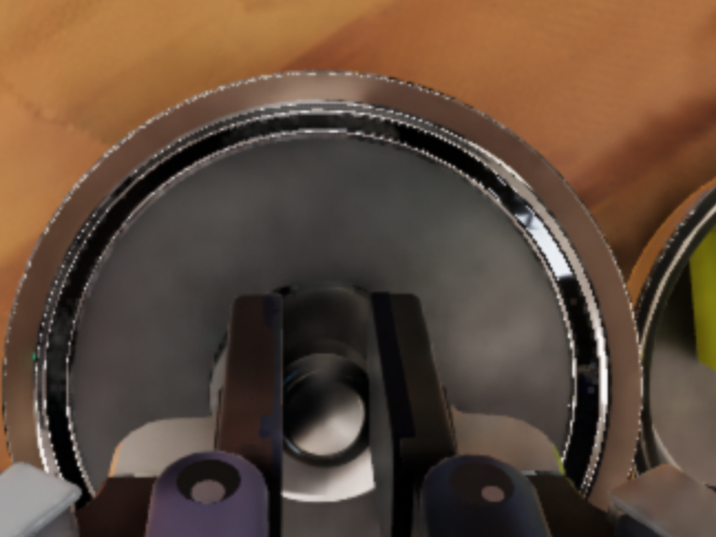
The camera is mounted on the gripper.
the surface at [398, 387] range from camera: 119 mm
the surface at [283, 177] or the surface at [688, 275] farther away: the surface at [688, 275]
the surface at [476, 131] range from camera: 152 mm
depth reading for the surface at [575, 325]: 159 mm
depth of the surface at [308, 277]: 152 mm
depth of the surface at [180, 219]: 152 mm
